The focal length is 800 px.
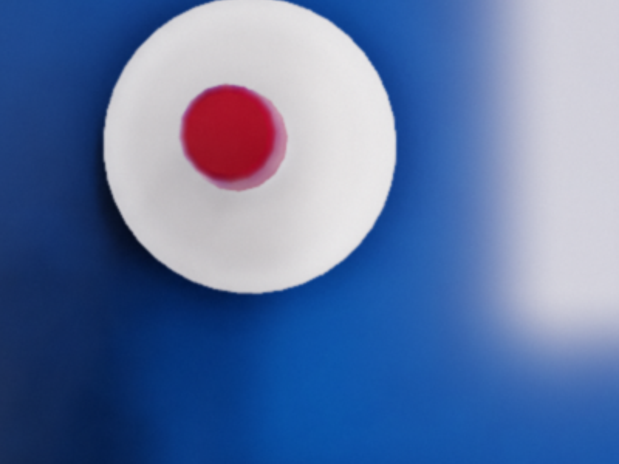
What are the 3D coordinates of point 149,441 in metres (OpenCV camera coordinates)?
(-0.020, 0.027, 0.100)

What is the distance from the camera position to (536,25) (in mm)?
98

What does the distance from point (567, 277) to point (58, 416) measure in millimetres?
66

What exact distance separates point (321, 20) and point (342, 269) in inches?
1.19

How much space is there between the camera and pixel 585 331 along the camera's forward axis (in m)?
0.100

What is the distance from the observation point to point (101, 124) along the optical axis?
3.83 inches

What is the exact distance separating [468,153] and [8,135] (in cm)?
5.6

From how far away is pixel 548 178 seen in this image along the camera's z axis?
3.89 inches

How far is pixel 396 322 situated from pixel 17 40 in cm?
5.7

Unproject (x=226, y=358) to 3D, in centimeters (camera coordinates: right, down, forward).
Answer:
(-1.0, 1.6, 10.0)

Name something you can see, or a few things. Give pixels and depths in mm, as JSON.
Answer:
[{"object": "red plug", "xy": [248, 149], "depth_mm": 58}]

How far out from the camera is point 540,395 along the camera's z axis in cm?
10.1

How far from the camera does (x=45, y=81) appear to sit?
0.097 metres

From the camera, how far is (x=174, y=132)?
0.277 feet

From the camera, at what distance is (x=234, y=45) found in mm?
85
